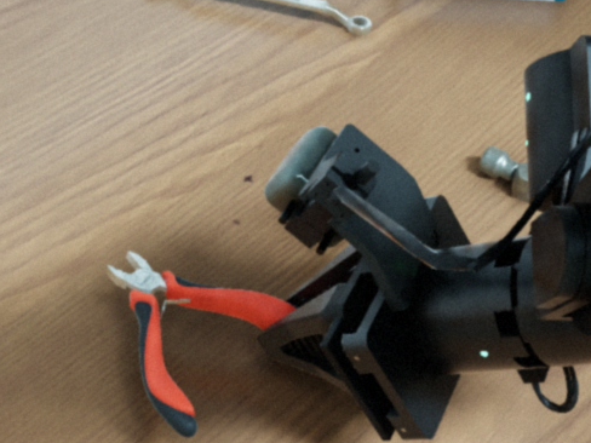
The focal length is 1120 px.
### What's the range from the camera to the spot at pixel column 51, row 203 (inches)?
25.7

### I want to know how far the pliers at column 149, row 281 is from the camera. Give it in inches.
22.2

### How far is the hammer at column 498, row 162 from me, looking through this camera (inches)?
27.0

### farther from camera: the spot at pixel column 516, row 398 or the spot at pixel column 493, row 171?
spot at pixel column 493, row 171

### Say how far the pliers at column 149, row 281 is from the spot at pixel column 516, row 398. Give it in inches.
7.8

